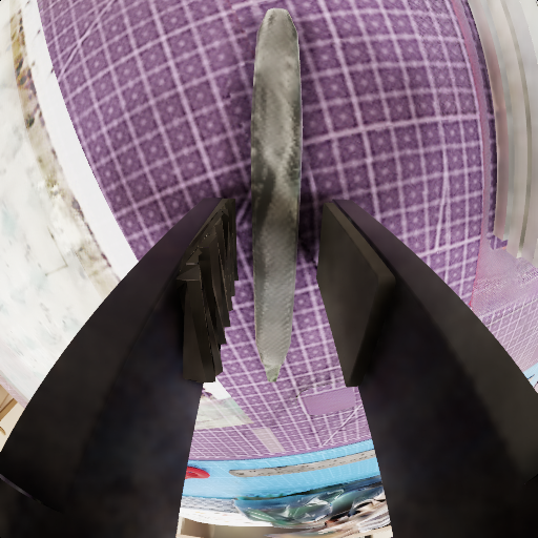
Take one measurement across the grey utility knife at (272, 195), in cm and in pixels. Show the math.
Actual span ≈ 1.4 cm
Edges: (251, 195), (300, 195)
Span in the image = 300 - 251 = 49 px
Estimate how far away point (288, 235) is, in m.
0.078
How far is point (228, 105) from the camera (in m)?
0.067
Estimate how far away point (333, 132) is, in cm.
7.0
